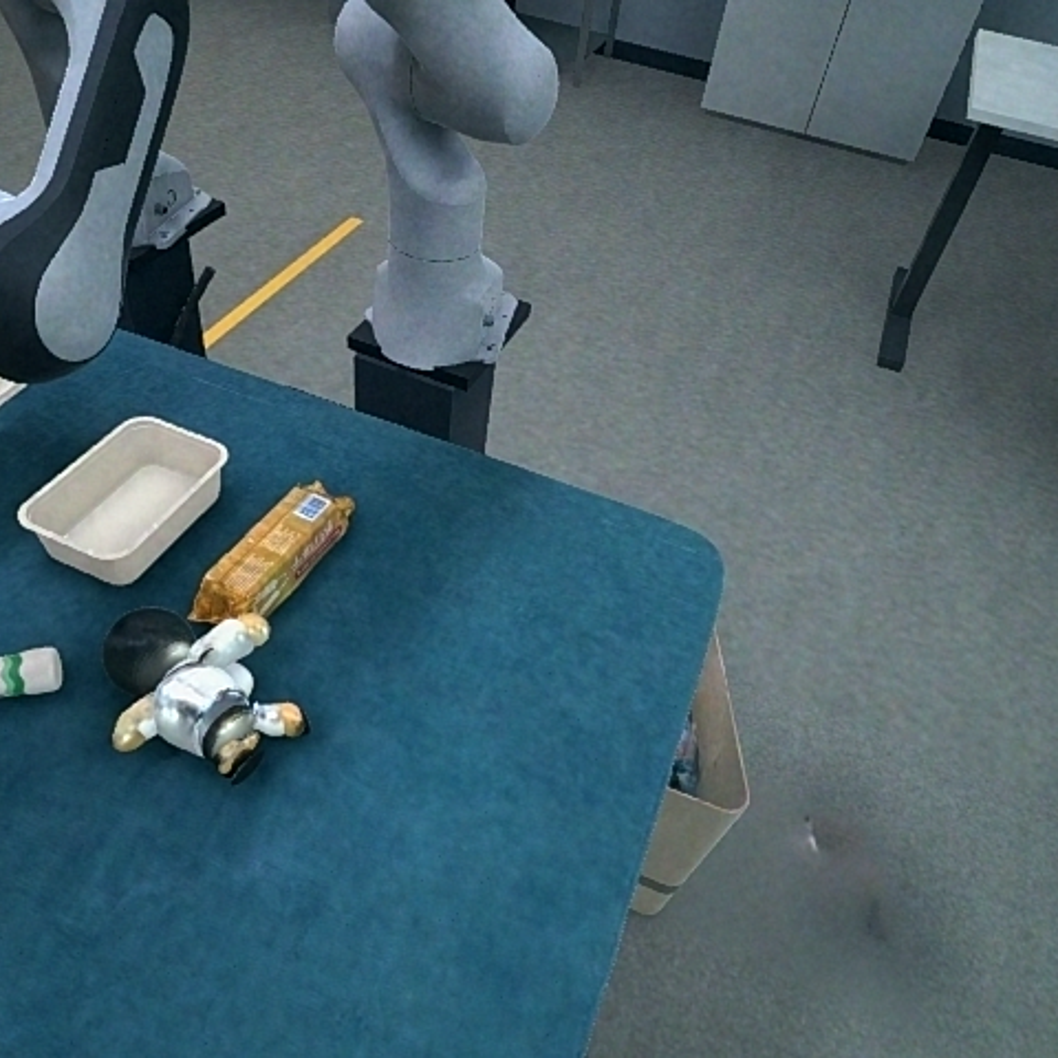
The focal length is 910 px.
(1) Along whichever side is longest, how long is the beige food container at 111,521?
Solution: I make the beige food container at 111,521 about 179 millimetres.
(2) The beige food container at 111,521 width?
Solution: Approximately 125 millimetres.
